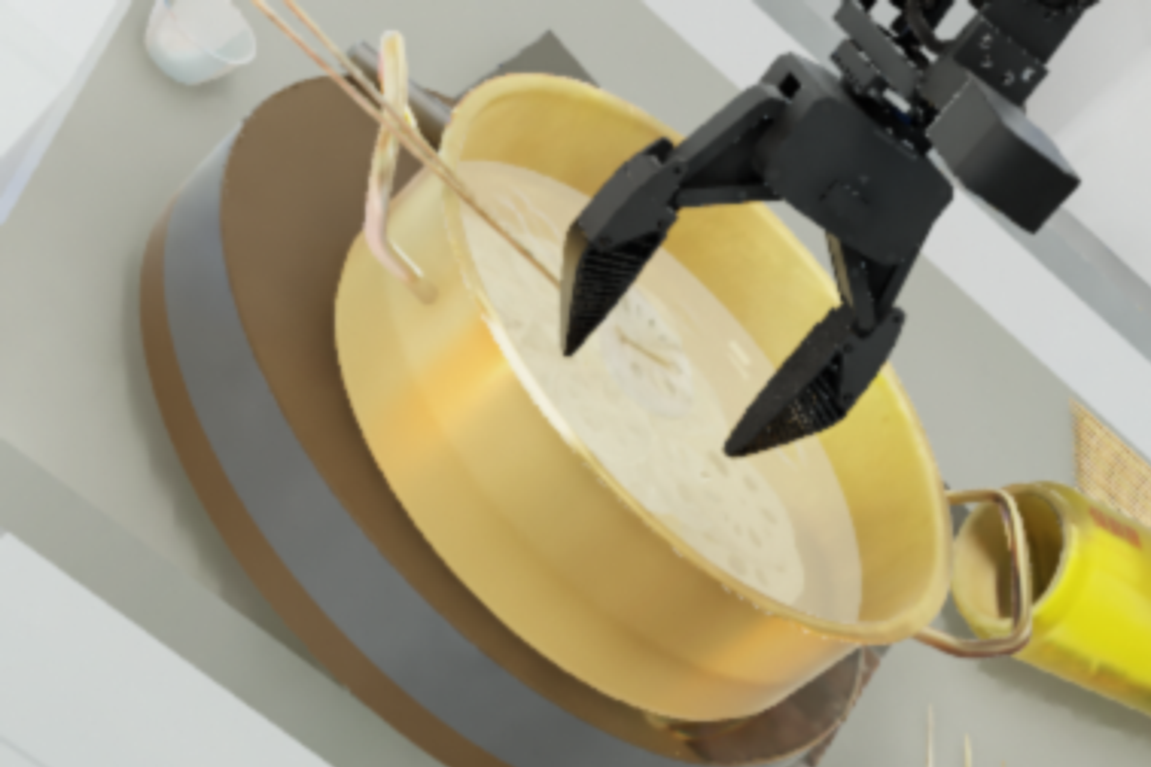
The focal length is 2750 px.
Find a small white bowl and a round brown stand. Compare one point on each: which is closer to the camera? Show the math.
Small white bowl: at (193, 56), depth ≈ 136.2 cm
Round brown stand: at (245, 217), depth ≈ 119.4 cm
Comparison: 119.4 < 136.2
Closer: round brown stand
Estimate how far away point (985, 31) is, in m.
1.075
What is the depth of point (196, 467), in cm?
115.7
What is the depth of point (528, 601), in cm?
113.7
